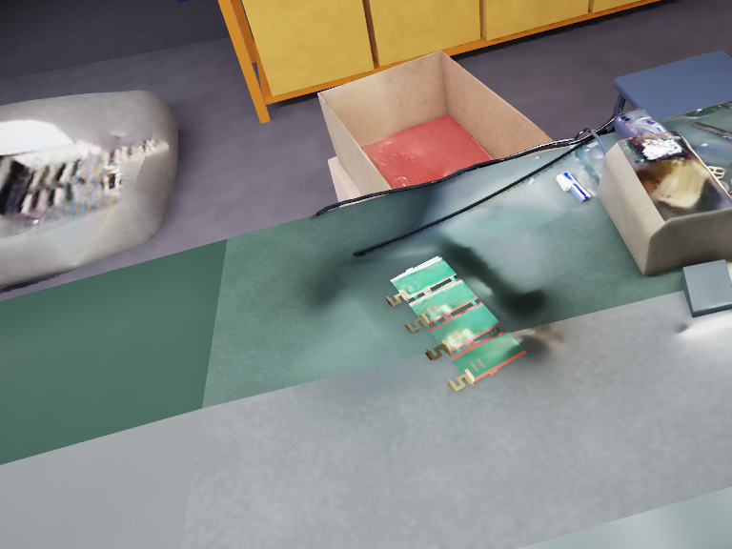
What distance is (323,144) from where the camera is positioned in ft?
7.728

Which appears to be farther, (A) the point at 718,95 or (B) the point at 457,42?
(B) the point at 457,42

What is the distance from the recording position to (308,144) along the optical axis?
7.783 feet

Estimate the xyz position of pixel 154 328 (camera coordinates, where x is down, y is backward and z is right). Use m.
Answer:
(0.076, -0.866, -0.296)

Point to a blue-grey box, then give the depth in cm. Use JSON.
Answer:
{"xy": [712, 292], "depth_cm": 73.5}

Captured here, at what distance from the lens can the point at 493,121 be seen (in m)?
1.443

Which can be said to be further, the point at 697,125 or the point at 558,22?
the point at 558,22

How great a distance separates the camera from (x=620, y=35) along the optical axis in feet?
8.227

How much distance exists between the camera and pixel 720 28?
2.425 m

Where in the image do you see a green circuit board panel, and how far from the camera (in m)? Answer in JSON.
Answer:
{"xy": [465, 329], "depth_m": 0.774}

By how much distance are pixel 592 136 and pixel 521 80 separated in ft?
5.133

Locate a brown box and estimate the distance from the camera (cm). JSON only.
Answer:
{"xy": [675, 219], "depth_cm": 71.2}

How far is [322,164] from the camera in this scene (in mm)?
2274

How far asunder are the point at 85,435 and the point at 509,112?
1045 millimetres

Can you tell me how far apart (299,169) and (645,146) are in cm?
161.5

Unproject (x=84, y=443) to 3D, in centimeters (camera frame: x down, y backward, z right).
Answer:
(20.8, -75.8, -34.6)

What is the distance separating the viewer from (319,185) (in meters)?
2.195

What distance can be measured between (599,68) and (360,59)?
925 mm

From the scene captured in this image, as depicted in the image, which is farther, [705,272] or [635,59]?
[635,59]

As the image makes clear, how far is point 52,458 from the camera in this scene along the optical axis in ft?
2.465
